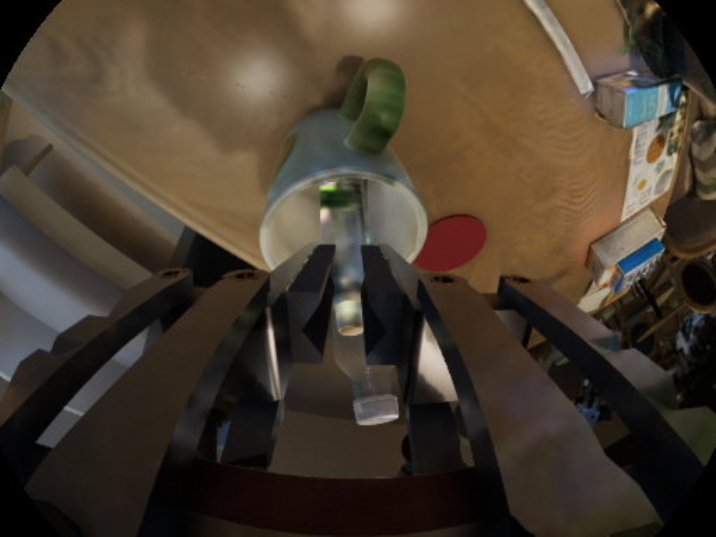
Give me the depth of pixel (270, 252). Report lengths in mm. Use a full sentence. The range from the camera to pixel (270, 252) is 139 mm.
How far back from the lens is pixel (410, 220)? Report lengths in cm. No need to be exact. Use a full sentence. In this image, the depth of pixel (410, 220) is roughly 15 cm.
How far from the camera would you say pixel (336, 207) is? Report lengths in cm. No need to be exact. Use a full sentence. From the viewpoint of this photo, pixel (336, 207) is 15 cm away.
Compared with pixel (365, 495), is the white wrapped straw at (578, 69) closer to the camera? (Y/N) N
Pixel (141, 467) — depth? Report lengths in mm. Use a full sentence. The estimated depth of pixel (141, 467) from the camera is 10 mm.
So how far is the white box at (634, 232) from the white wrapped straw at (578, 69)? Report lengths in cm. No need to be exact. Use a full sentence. distance from the white box at (634, 232) to the white wrapped straw at (578, 69) is roughly 33 cm
